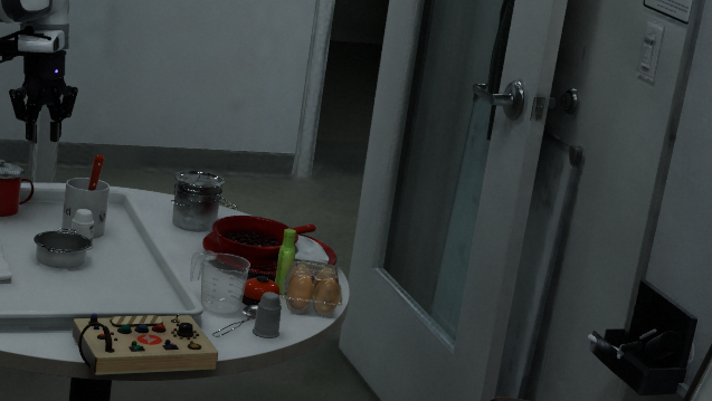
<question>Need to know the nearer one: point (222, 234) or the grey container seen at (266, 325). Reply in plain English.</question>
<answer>the grey container seen at (266, 325)</answer>
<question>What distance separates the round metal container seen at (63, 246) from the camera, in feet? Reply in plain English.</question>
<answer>I'd say 8.4 feet.</answer>
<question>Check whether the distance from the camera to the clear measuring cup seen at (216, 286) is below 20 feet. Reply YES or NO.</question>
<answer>YES</answer>
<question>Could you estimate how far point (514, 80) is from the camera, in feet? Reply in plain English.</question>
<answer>Close to 10.4 feet.</answer>
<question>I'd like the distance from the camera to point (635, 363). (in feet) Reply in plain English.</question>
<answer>I'd say 9.4 feet.</answer>
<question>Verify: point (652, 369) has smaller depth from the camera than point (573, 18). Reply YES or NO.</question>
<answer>YES</answer>
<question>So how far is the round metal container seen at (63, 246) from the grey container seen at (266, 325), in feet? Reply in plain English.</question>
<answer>Straight line: 1.5 feet.</answer>
